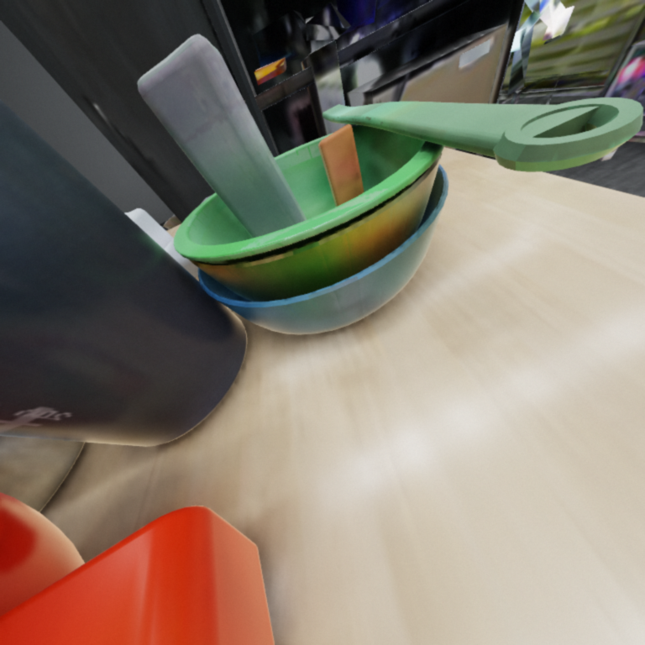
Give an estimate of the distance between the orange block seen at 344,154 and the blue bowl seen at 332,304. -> My estimate is 3.6 inches.
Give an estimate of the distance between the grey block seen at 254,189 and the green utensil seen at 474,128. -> My estimate is 3.8 inches.
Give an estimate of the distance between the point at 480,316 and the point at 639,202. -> My estimate is 4.2 inches.
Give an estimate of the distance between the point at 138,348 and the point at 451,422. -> My estimate is 4.6 inches.
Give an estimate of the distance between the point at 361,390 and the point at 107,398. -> My estimate is 3.7 inches.
